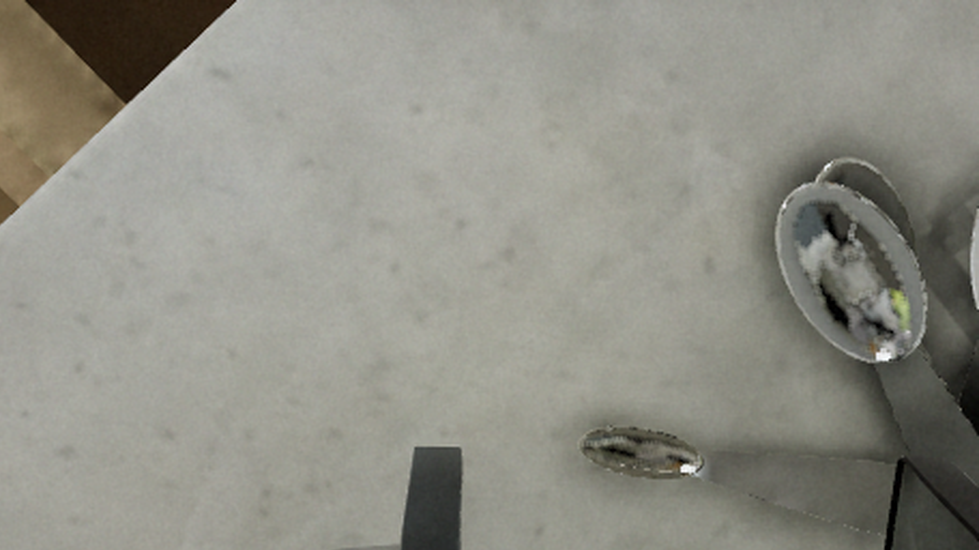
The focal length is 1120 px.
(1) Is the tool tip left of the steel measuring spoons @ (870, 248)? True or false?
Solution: true
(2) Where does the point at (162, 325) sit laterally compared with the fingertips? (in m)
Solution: My estimate is 0.097 m left.
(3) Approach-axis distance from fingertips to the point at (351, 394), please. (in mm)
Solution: The point at (351, 394): 82 mm.
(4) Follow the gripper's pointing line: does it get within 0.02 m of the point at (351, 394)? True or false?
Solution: false
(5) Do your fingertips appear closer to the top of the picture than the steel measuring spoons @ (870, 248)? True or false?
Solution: False.
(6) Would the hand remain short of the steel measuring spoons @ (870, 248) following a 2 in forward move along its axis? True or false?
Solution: true
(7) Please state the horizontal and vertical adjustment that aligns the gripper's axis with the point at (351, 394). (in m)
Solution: The alignment correction needed for the point at (351, 394) in the gripper's frame is 0.056 m left and 0.014 m down.
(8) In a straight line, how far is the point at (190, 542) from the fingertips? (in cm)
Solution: 13.5 cm in a straight line.
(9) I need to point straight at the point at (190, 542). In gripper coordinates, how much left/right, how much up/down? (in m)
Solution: The gripper should go 0.094 m left and 0.051 m down.
